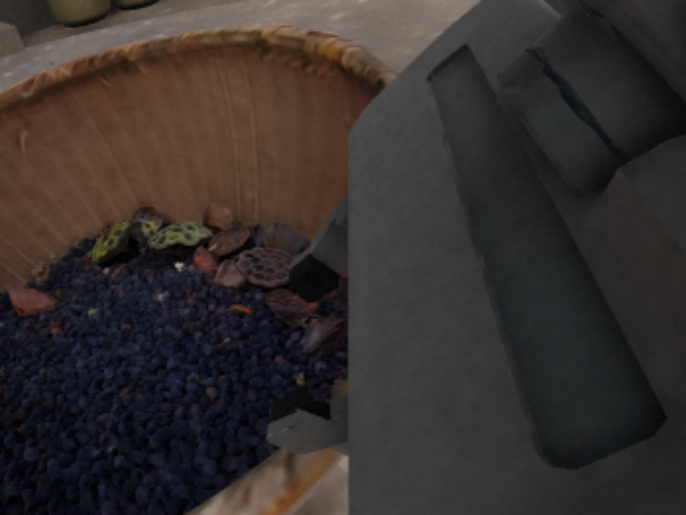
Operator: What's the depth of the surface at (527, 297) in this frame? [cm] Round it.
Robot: 9 centimetres
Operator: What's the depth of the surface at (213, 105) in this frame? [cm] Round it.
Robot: 61 centimetres
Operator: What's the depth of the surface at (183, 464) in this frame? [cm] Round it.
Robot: 33 centimetres
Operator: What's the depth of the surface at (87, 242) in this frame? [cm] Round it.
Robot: 65 centimetres
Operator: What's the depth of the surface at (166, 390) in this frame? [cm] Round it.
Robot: 40 centimetres
